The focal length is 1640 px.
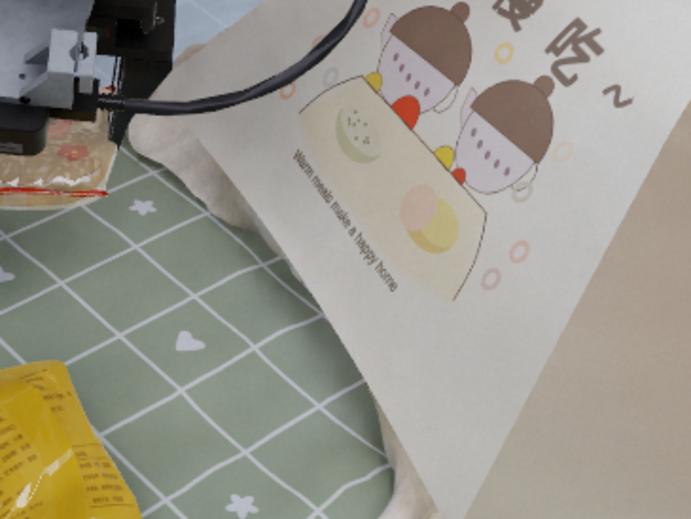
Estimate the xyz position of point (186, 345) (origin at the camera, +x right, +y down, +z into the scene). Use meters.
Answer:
(-0.080, 0.043, 0.833)

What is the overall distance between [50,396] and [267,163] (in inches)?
8.04

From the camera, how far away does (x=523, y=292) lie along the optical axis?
2.461ft

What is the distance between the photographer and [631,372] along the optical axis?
734 millimetres

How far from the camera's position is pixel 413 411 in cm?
77.6

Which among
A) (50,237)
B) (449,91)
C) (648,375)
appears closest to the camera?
(648,375)

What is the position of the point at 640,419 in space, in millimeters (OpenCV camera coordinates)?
(132, 71, 739)

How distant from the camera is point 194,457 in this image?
0.778m

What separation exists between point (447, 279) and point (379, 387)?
62mm

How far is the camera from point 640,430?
0.739 meters

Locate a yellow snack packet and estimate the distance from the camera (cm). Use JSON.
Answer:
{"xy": [14, 468], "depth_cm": 70.9}

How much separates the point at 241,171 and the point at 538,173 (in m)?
0.199

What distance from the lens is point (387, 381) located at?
0.791 metres

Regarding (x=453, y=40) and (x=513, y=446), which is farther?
(x=453, y=40)

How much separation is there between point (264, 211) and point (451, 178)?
0.124 metres

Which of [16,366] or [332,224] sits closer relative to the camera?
[16,366]

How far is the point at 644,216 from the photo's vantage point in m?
0.725

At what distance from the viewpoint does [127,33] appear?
2.340 ft
